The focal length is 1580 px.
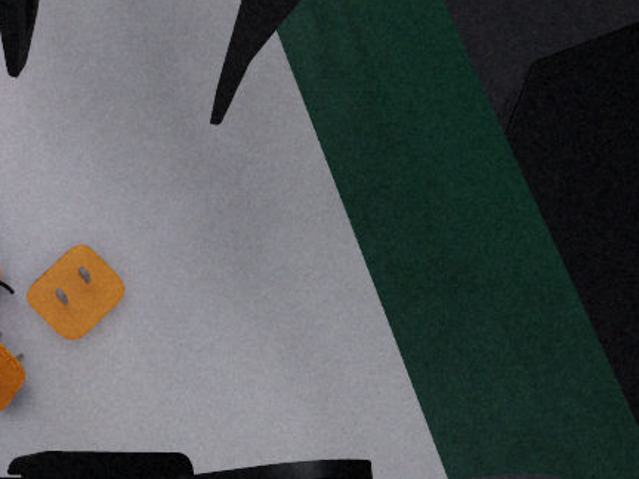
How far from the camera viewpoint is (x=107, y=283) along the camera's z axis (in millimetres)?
642

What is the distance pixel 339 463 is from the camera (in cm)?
42.7

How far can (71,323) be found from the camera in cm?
63.7

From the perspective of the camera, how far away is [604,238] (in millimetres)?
1199

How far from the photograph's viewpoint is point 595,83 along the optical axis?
4.025ft

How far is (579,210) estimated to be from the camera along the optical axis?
3.943 ft

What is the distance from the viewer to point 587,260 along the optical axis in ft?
3.916

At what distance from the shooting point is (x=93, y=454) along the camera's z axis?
1.618 feet

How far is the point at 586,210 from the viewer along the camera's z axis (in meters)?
1.202
